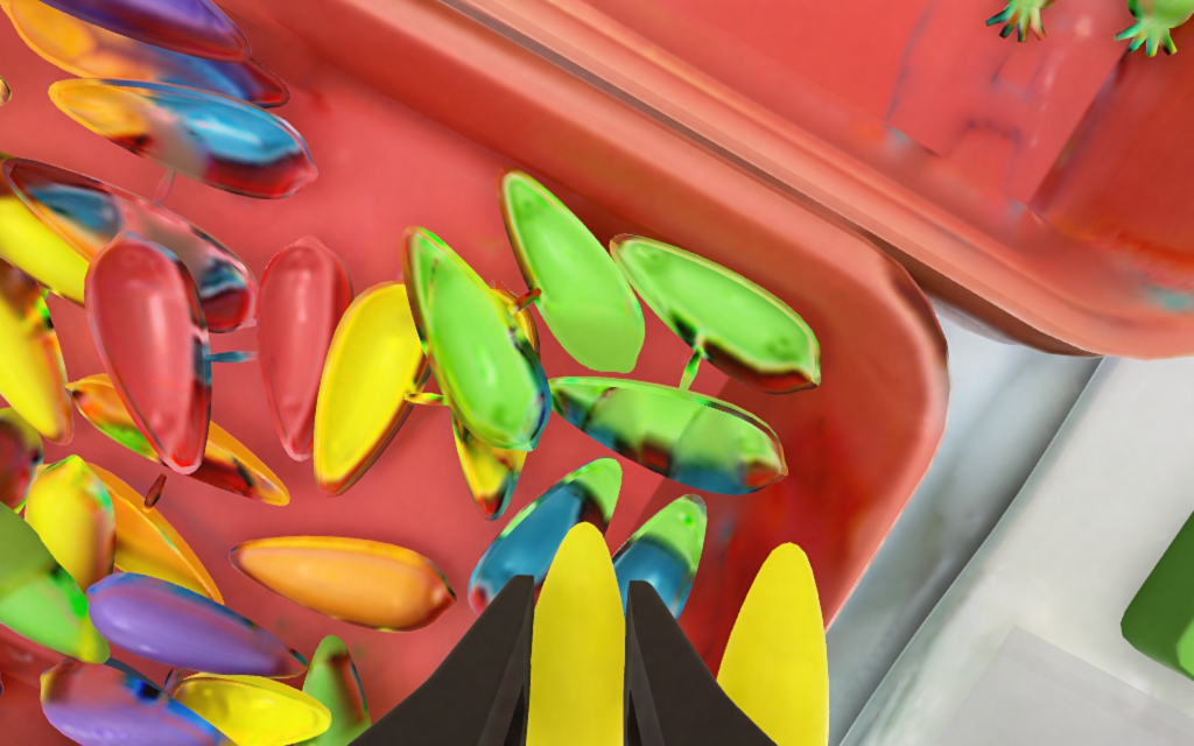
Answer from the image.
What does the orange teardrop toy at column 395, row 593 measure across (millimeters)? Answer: 19 millimeters
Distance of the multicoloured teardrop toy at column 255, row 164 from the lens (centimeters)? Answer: Estimated at 16.9 centimeters.
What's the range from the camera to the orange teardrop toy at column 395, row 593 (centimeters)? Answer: It's 17.5 centimeters away.
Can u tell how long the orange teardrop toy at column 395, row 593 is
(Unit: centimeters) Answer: 5.5 centimeters end to end.
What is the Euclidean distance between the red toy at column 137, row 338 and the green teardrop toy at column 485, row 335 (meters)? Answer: 0.073 meters or so.
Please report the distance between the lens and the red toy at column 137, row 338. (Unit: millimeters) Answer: Close to 160 millimeters.
